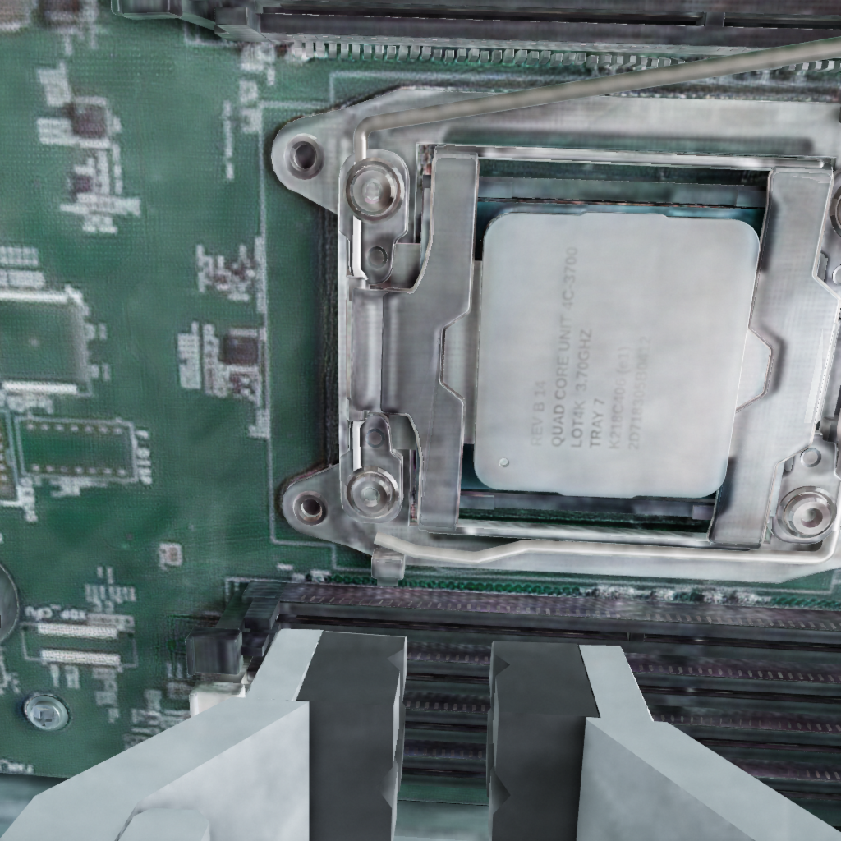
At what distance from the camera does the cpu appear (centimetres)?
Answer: approx. 11.5 centimetres
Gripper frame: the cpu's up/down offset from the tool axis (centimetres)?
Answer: 3.1 centimetres up
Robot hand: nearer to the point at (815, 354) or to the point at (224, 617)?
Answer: the point at (224, 617)
